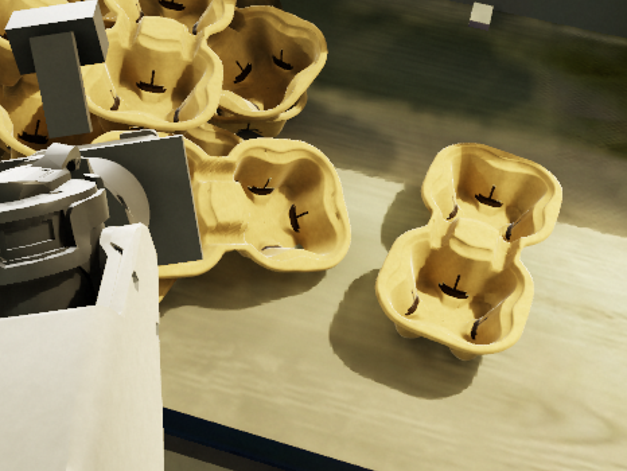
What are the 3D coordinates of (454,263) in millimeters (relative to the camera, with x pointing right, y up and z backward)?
(108, -21, -642)

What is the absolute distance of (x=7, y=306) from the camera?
27.4cm

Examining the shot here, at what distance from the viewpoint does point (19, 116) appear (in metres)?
0.626

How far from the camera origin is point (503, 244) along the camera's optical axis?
658 millimetres

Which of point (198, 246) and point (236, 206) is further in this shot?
point (236, 206)

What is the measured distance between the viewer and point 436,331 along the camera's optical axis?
57.8cm

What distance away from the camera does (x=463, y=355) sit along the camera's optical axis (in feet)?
1.990

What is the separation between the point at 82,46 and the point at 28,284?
160 millimetres

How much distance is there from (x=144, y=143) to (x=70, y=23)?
67mm

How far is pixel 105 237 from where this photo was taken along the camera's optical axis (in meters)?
0.291

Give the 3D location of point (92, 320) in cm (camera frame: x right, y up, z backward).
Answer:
(-6.5, -2.5, -24.2)

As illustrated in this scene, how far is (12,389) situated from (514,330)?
42.6 cm

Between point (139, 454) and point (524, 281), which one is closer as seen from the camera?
point (139, 454)

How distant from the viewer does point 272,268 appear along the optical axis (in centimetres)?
60.6

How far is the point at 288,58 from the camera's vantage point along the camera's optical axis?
2.405ft

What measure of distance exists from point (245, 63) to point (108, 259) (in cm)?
48.9

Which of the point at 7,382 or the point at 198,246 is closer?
the point at 7,382
